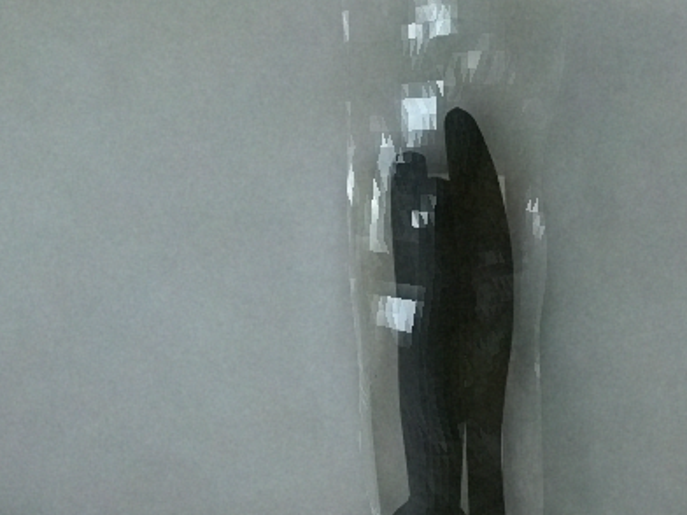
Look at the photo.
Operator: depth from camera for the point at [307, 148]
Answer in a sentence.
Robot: I'd say 6.0 inches.
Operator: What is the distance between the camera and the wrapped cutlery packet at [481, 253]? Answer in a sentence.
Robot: I'd say 5.0 inches.
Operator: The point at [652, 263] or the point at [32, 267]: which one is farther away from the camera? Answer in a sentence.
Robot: The point at [32, 267] is further away.
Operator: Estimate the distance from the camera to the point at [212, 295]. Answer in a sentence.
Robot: I'd say 6.6 inches.
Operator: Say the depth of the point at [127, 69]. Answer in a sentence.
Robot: It's roughly 6.2 inches from the lens.
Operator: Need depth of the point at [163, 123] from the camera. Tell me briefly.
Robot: About 6.2 inches from the camera.
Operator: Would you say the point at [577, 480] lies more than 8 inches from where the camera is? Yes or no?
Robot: no
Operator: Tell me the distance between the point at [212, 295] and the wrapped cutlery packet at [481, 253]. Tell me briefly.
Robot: roughly 3.3 inches
